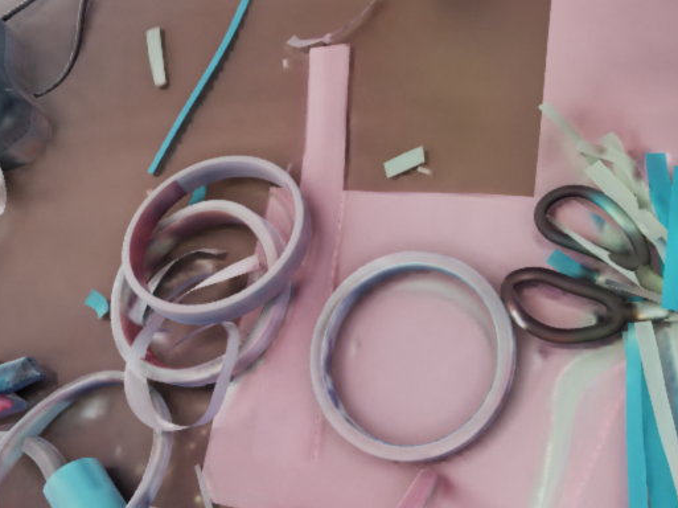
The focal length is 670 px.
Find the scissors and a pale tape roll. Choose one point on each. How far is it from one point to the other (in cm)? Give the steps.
Scissors: pixel (598, 331), depth ≈ 26.5 cm
Pale tape roll: pixel (473, 279), depth ≈ 28.4 cm
Difference across the image ≈ 5.2 cm
Depth difference = 28.4 − 26.5 = 1.9 cm
Distance = √(difference across the image² + depth difference²) = √(5.2² + 1.9²) = 5.5 cm
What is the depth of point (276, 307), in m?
0.305
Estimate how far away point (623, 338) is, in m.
0.267
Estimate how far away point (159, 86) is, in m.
0.380
